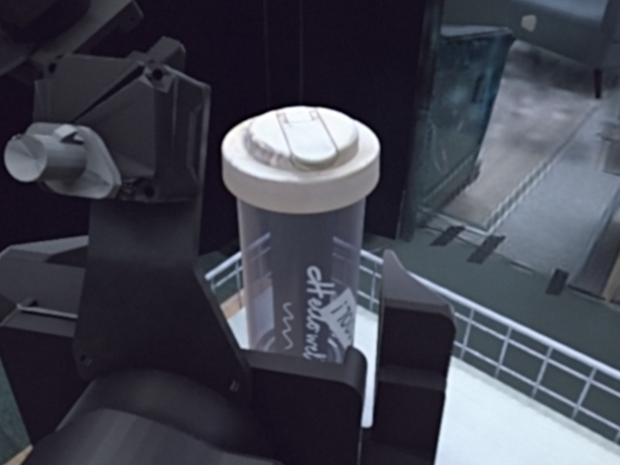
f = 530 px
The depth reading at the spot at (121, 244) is 0.117 metres.
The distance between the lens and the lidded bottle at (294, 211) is 0.252 metres.
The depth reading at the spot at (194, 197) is 0.113 metres.
